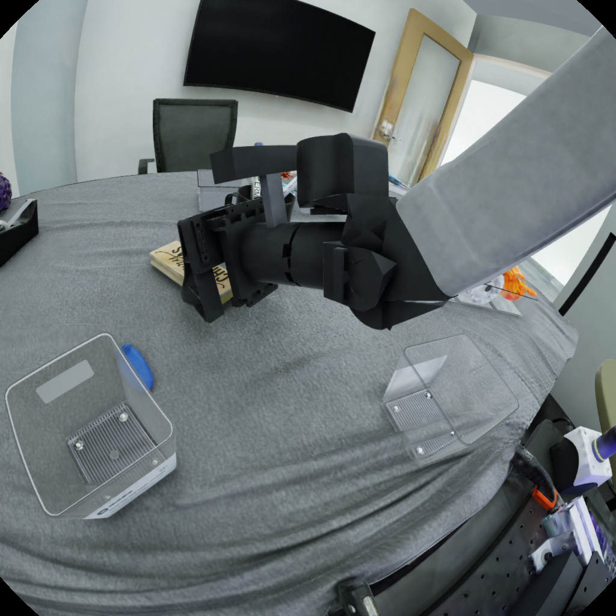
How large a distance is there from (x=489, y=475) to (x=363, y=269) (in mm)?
235

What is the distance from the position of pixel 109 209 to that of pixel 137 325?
0.37 m

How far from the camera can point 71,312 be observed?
261mm

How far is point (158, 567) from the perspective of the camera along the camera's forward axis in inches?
4.45

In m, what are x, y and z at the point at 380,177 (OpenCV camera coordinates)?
(0.050, -0.091, 0.178)

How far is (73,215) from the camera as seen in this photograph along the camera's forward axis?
42.4 cm

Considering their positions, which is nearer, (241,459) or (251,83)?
(241,459)

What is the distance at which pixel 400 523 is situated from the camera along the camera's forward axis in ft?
0.57

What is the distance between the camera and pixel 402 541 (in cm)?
15.1

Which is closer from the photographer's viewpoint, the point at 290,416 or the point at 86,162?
the point at 290,416

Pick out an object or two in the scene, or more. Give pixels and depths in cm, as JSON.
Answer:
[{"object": "stop button box", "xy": [572, 454], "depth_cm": 21.3}, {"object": "clear plastic holder", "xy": [420, 365], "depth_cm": 26.2}, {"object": "clear container", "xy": [73, 375], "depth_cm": 15.5}, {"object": "black tape dispenser", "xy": [23, 232], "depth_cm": 30.4}]

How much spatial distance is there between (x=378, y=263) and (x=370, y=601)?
0.21 meters

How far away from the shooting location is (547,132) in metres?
0.06

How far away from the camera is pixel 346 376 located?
0.30 m

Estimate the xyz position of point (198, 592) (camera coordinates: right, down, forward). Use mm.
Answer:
(-69, 180, 102)

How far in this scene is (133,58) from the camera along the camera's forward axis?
976 mm

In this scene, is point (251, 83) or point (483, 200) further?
point (251, 83)

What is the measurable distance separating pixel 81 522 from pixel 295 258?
27.5cm
